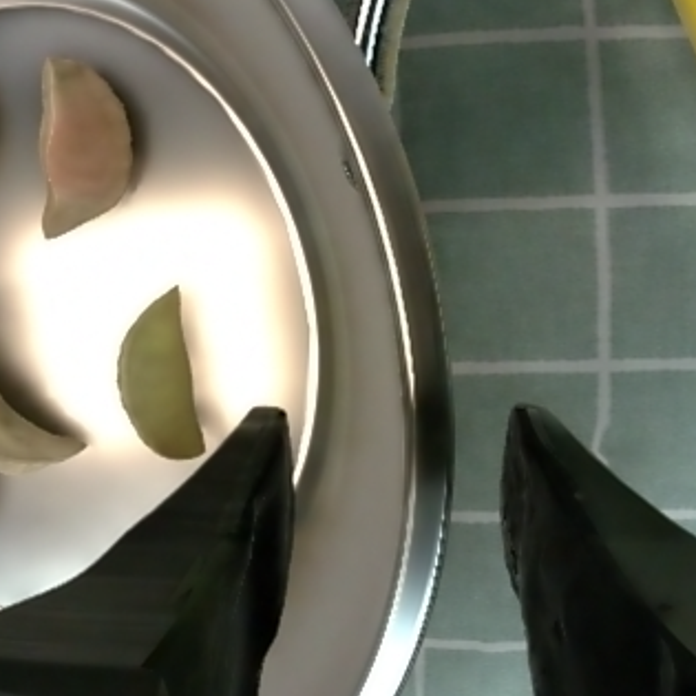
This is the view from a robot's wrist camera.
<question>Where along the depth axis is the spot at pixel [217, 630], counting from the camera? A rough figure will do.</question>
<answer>7 centimetres</answer>
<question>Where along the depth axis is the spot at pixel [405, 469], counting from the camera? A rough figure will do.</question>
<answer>12 centimetres</answer>
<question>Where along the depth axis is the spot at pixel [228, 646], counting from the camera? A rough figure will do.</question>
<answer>8 centimetres</answer>
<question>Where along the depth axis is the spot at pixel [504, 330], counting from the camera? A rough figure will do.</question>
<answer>18 centimetres</answer>
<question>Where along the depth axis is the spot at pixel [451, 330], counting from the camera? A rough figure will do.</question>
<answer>18 centimetres</answer>
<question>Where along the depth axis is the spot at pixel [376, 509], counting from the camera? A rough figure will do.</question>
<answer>17 centimetres</answer>
